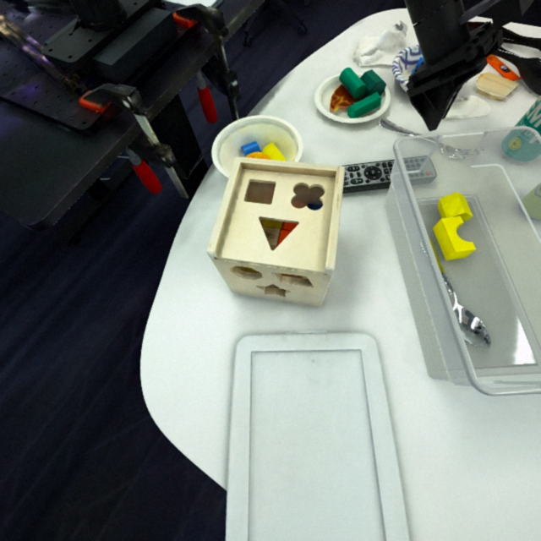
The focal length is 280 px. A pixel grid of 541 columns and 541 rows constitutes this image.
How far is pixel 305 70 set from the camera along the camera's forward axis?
635 millimetres

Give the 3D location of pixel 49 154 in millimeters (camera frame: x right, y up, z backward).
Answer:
(-305, 161, -385)

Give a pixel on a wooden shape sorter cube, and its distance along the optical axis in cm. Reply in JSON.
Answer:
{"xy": [308, 248], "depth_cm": 31.4}

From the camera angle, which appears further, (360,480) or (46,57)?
(46,57)

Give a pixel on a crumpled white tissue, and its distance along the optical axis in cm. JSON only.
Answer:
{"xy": [380, 47], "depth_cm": 62.3}

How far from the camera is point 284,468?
1.111 ft

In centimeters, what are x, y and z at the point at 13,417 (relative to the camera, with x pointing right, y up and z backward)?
(-101.2, -57.7, -109.6)

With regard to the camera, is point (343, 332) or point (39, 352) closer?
point (343, 332)

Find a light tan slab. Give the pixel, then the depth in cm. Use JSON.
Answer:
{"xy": [485, 89], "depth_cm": 56.0}

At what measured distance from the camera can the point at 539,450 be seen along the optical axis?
0.333 m

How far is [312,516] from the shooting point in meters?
0.319

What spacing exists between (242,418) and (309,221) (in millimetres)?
262

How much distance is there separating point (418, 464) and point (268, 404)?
193 mm

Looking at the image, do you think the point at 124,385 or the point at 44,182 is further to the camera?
the point at 124,385

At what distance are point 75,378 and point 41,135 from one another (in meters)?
1.078

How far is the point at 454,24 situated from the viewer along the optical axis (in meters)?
0.365

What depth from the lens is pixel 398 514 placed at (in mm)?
311

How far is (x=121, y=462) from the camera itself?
1010 millimetres

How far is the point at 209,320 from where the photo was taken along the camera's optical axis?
16.65 inches

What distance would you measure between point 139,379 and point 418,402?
1.078 m
